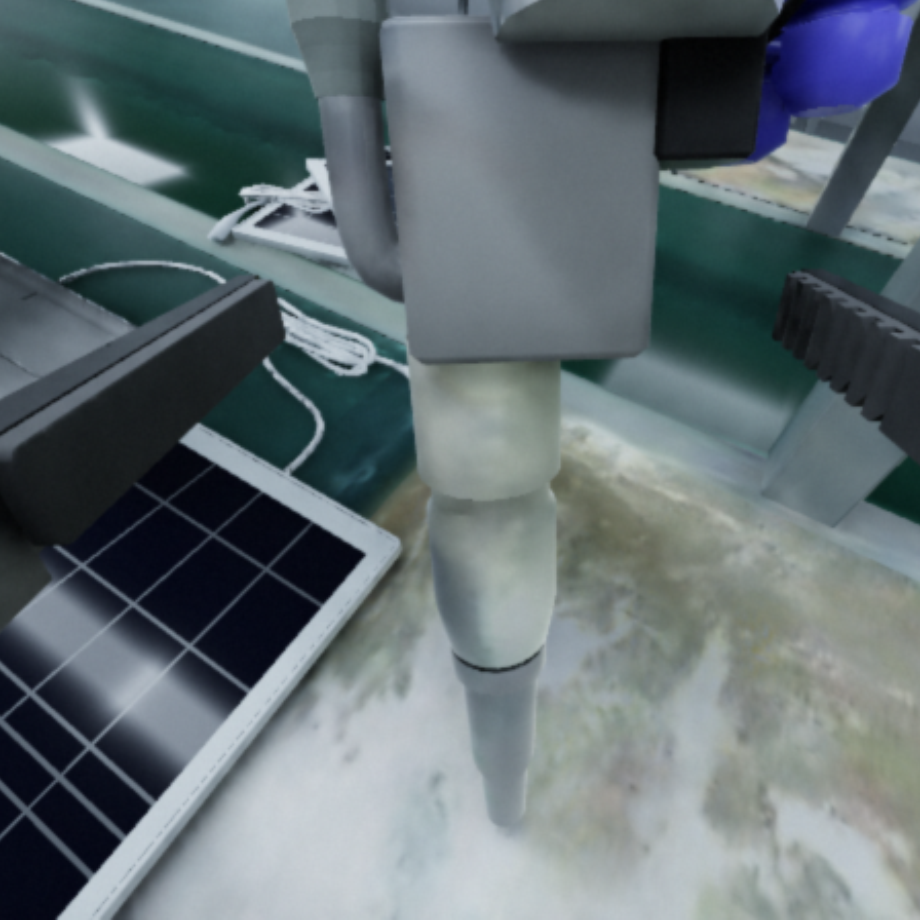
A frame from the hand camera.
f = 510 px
Input: How would you describe where the spot at pixel (x=582, y=672) is, relative to the fingers, on all three gripper axes?
Output: 0.023 m right, then 0.155 m down, then 0.030 m forward.
Input: How would you describe where the spot at pixel (x=873, y=576) is, relative to the fingers, on all three gripper axes?
Output: 0.167 m right, then 0.160 m down, then 0.081 m forward.
Input: How far ahead of your fingertips is the spot at pixel (x=705, y=296), counting only the way the gripper faces?
Output: 0.311 m.
Input: how far left or right do the fingers have to go to be in line with the spot at pixel (x=705, y=296)
Output: 0.151 m right.
